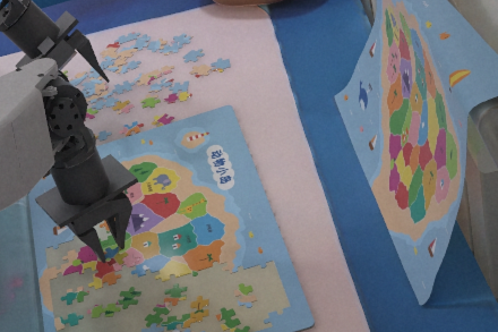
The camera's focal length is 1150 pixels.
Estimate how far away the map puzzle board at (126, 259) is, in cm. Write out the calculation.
Real span: about 29.8 cm
Edges: (39, 286), (273, 215)
Span in the image = sqrt((273 - 39)^2 + (286 - 215)^2) = 245 px
Distance = focal length * real span / span in the image = 1150 * 29.8 / 245 = 139.9 cm
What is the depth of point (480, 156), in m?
1.153
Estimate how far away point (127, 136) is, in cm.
160.3
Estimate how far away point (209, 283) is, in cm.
133.3
